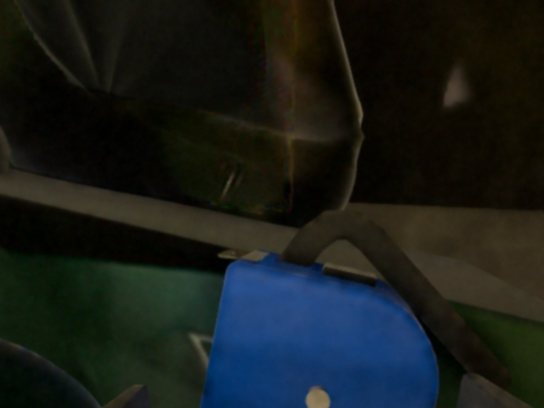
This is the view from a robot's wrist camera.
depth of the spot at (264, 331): 9.4 cm
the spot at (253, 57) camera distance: 17.6 cm
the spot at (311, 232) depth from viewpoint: 10.8 cm
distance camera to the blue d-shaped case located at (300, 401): 9.2 cm
